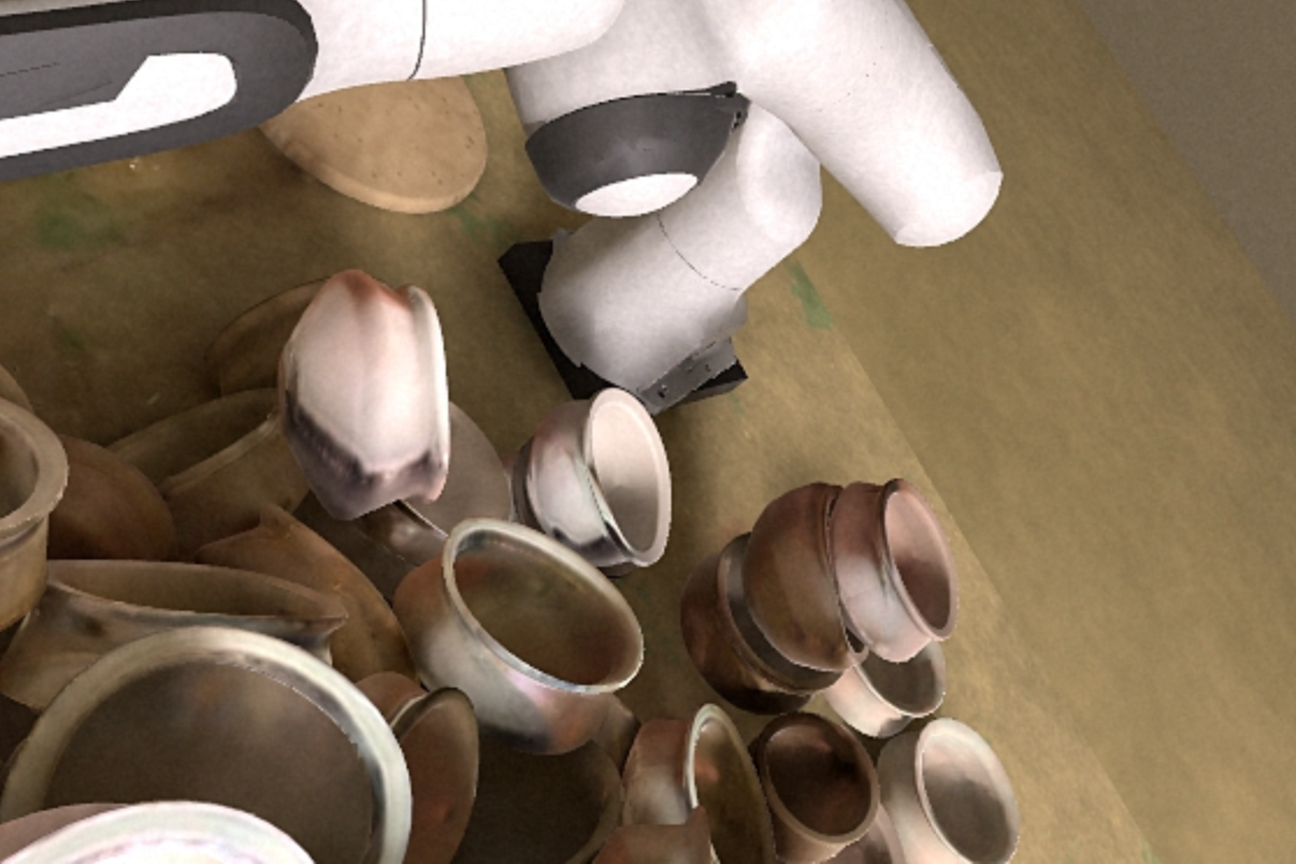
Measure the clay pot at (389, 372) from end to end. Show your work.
Real size ~ 13.2 cm
Endpoints: (353, 269), (371, 510)
Apparent size = sqrt((371 - 353)**2 + (510 - 269)**2) = 242 px
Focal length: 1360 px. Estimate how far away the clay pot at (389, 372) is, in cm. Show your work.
Depth = focal length * real size / apparent size = 1360 * 13.2 / 242 = 74.2 cm
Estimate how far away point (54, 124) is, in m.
0.483
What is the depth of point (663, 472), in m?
1.016
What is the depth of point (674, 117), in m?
0.696
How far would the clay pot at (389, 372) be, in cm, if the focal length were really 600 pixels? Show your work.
Depth = focal length * real size / apparent size = 600 * 13.2 / 242 = 32.7 cm
